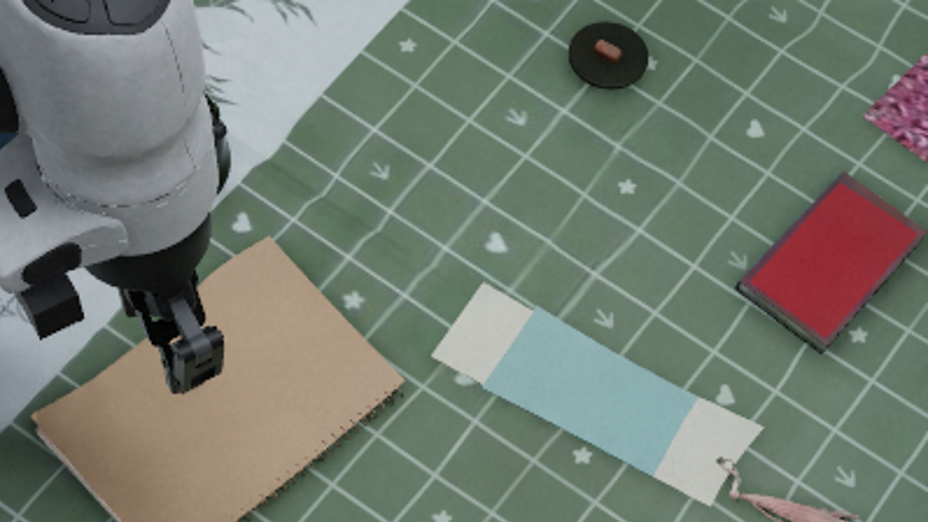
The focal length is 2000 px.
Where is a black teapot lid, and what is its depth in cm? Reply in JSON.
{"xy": [607, 45], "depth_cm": 144.2}
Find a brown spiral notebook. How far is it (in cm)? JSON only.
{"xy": [276, 404], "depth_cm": 131.0}
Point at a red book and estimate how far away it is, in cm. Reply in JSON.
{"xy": [800, 278], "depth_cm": 136.0}
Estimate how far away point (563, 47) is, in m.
1.458
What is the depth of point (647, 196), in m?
1.402
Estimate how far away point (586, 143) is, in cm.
142.1
